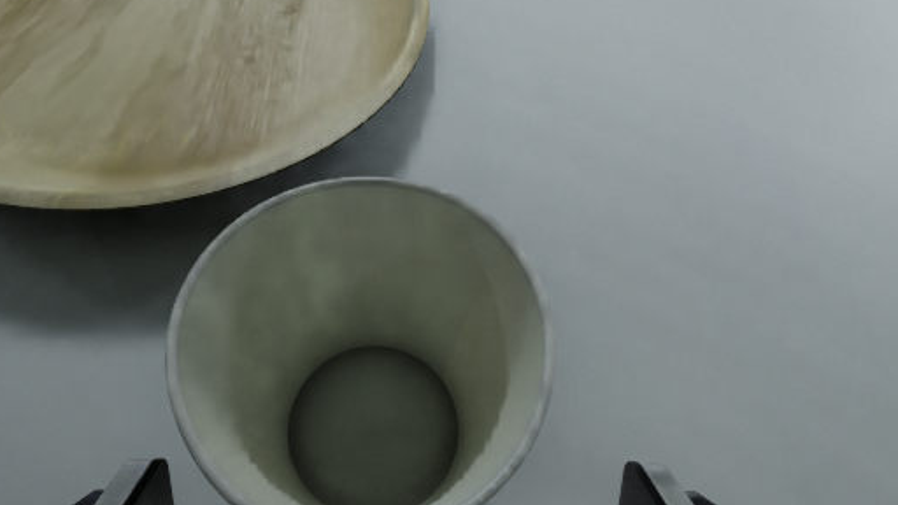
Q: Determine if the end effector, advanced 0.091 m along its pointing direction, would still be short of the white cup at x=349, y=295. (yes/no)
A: No.
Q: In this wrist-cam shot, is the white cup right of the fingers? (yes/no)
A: No.
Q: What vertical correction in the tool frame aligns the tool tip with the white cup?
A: Up by 0.016 m.
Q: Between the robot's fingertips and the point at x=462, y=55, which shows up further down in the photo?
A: The robot's fingertips.
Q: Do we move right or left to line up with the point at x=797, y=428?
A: Right.
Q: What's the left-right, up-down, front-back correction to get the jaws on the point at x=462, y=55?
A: Right by 0.032 m; up by 0.090 m; forward by 0.192 m.
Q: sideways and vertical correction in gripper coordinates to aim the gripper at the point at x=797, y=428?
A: Right by 0.136 m; down by 0.036 m.
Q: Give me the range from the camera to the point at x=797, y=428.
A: Approximately 0.199 m.
